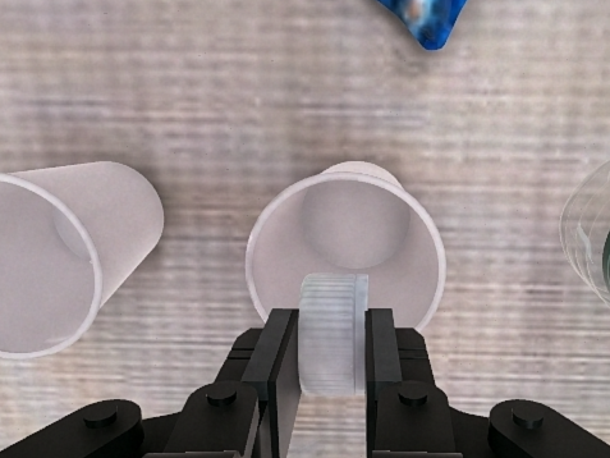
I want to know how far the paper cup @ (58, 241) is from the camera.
roughly 27.9 cm
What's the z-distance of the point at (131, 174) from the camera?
roughly 26.5 cm
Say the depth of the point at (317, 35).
roughly 24.8 cm
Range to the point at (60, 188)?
roughly 20.7 cm
